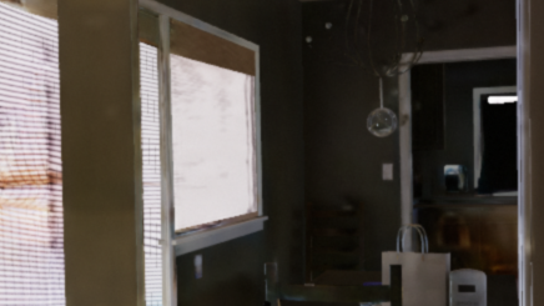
(1) Range to point (72, 181)?
Solution: Close to 110.1 cm.
(2) How far is point (117, 274) from where the picture was taken?
Solution: Maybe 110.6 cm.
(3) If you stretched a string from point (523, 13) straight to point (74, 13), how long would it be?
Solution: Somewhere around 62.2 cm.
(4) Tell me if point (117, 134) is nearer to the camera than 63 cm. (yes/no)
Solution: No
(5) what is distance of point (92, 160) to the camera
Solution: I'd say 110.4 cm.
(6) How far would I have to move to get from point (92, 160) to point (130, 297) in a straight line?
Solution: They're about 19.8 cm apart.
(7) How far are point (117, 134) and point (72, 181) from each other?
Solution: Straight line: 9.0 cm.
